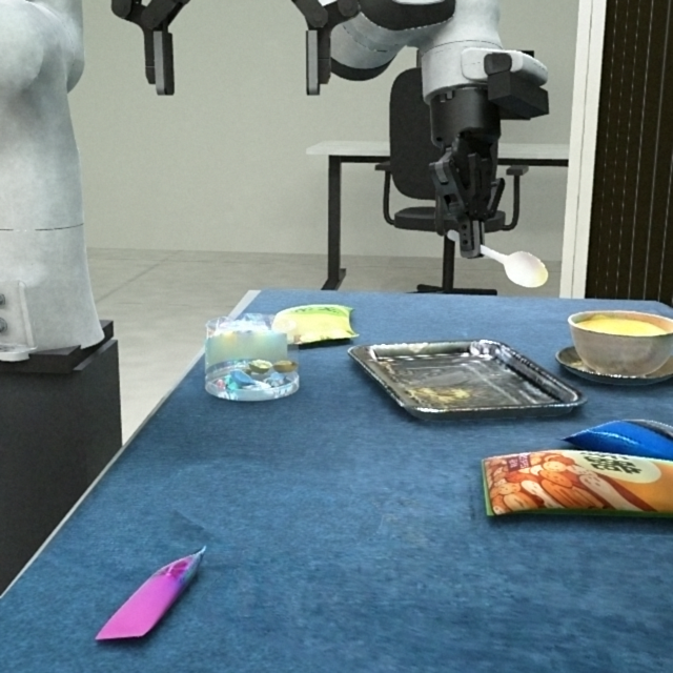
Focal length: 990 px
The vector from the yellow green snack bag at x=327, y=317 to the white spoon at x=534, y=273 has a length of 12.7 in.
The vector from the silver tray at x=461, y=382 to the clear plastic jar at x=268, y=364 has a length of 8.7 in.
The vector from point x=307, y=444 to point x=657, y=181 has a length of 40.7 in.
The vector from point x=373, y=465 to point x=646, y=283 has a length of 40.8 in.
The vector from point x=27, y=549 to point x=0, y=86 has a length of 21.3 in.
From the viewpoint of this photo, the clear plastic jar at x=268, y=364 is 39.7 in away.
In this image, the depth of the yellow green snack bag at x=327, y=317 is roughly 49.6 in.
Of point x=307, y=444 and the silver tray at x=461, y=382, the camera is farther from the silver tray at x=461, y=382.
